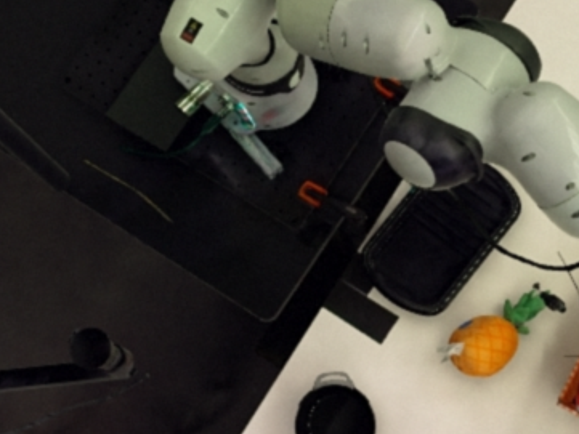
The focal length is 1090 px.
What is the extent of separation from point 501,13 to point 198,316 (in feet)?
3.29

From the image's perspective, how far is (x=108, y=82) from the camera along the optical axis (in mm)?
1734

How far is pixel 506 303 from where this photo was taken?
1.60 m

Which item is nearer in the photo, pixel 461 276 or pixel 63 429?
pixel 461 276

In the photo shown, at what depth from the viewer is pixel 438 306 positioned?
63.13 inches

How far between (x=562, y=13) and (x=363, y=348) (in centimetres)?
62.5

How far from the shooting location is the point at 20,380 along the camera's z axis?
1.25 meters

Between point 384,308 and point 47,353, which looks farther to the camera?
point 47,353

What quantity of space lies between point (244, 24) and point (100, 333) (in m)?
0.41

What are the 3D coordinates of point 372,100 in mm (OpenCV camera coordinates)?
(129, -181, 1678)

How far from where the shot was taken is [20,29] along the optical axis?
1.79 metres

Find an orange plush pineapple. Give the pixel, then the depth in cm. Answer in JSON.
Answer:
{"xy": [488, 356], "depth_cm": 153.1}

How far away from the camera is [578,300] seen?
1.61 meters

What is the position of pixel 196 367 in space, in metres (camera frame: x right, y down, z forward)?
(-0.205, 0.333, 2.430)

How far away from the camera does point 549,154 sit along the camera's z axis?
110.5 cm

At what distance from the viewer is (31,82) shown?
5.780ft

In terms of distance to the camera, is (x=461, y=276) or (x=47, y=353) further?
(x=47, y=353)

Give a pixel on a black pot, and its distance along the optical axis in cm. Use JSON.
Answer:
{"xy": [334, 417], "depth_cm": 160.0}

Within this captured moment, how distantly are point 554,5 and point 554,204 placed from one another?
27.68 inches
